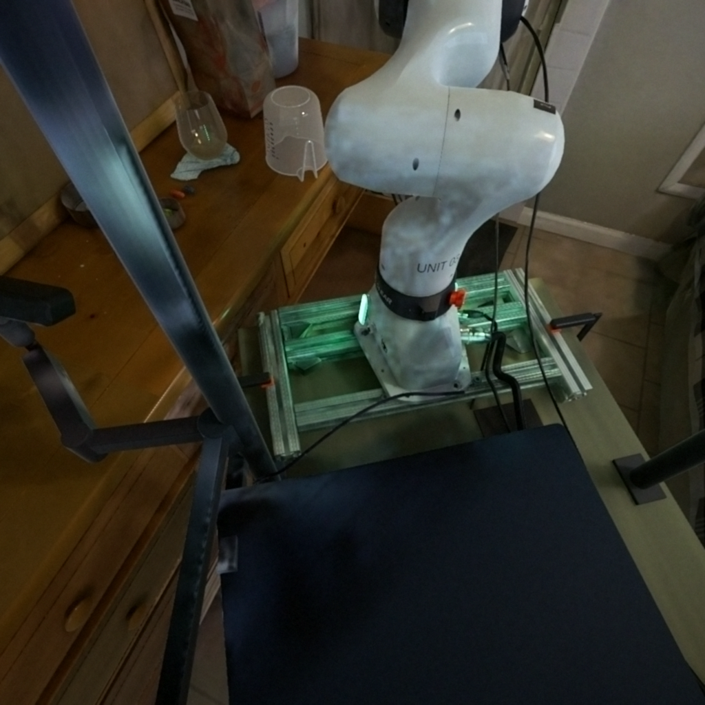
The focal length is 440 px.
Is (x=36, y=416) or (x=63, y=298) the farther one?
(x=36, y=416)

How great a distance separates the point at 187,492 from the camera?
87.5cm

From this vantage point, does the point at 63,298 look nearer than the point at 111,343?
Yes

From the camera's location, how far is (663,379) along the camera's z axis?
160.5 centimetres

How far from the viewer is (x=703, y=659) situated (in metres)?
0.545

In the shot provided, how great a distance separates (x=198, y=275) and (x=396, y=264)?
14.21 inches

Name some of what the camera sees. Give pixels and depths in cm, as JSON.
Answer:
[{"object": "clear plastic measuring jug", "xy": [299, 122], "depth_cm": 80.7}, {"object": "light blue cloth", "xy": [190, 163], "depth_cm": 89.7}, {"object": "clear stemless drinking glass", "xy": [197, 115], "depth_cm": 80.8}]

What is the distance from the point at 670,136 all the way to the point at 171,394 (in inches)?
74.34

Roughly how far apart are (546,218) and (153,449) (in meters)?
1.932

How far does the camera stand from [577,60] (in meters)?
1.485

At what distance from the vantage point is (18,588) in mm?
495

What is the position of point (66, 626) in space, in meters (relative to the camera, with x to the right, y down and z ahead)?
(-0.408, 0.392, 0.624)

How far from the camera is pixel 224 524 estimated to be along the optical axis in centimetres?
45.0

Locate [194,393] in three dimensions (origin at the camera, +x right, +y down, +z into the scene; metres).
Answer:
(-0.282, 0.073, 0.779)

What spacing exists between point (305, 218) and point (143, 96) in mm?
403

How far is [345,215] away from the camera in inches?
48.58

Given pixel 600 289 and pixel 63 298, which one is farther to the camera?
pixel 600 289

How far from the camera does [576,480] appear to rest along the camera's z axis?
0.479 metres
